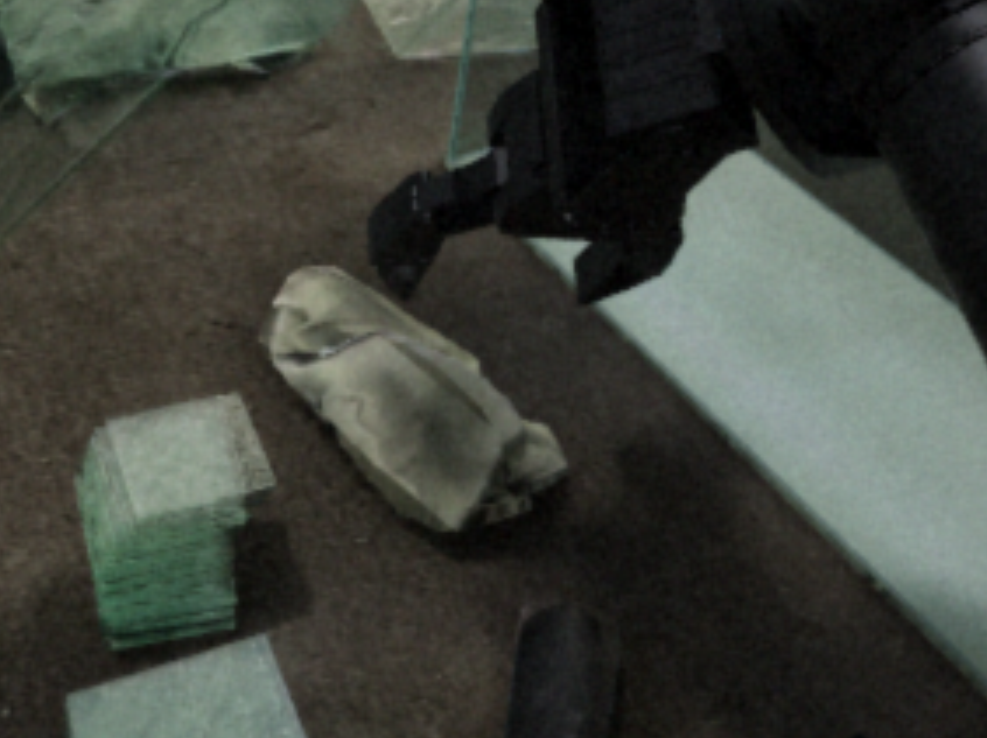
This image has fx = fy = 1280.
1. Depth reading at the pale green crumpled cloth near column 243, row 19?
From where the picture was taken, the pale green crumpled cloth near column 243, row 19 is about 112.0 cm away.
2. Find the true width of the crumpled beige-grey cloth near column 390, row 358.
The crumpled beige-grey cloth near column 390, row 358 has a width of 9.8 cm.
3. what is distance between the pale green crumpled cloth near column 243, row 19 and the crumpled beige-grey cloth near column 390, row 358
The distance separating the pale green crumpled cloth near column 243, row 19 and the crumpled beige-grey cloth near column 390, row 358 is roughly 48.1 cm.
